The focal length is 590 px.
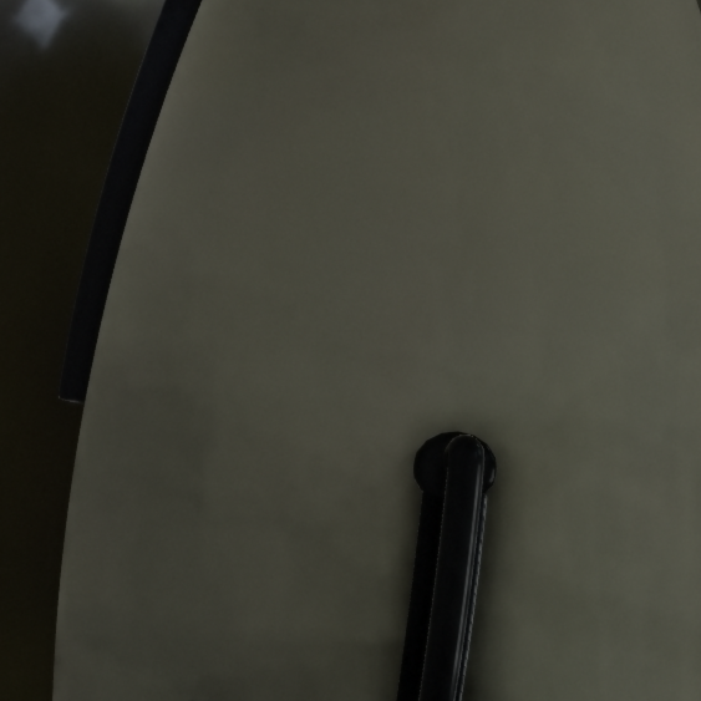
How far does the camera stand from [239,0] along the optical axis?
0.183m

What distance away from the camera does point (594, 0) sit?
14.5 cm

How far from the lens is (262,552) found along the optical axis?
12.6 cm

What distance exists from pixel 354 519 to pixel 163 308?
0.075m

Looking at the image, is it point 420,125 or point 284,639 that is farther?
point 420,125

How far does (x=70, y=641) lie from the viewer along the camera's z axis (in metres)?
0.132

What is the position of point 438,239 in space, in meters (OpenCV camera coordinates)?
(0.021, -0.026, 0.136)

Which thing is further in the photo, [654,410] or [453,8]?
[453,8]

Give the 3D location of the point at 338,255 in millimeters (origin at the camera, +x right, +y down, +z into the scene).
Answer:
(-3, -23, 142)

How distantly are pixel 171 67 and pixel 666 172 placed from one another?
6.36 inches

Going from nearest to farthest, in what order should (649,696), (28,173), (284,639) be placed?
(649,696) < (284,639) < (28,173)

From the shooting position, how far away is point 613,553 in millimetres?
106

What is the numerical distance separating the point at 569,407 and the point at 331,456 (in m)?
0.052

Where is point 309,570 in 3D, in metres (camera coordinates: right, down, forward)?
(-0.009, 0.048, 0.122)

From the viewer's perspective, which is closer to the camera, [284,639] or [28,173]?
[284,639]

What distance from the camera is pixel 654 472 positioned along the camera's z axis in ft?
0.355

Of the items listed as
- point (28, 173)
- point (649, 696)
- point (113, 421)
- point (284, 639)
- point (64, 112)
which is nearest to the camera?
point (649, 696)

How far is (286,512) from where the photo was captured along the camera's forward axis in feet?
0.416

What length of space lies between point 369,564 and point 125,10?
1.548ft

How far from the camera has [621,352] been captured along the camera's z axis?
0.117 m

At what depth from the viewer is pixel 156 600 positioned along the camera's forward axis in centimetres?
12.9

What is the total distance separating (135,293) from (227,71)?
78 mm

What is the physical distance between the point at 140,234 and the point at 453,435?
10.5cm
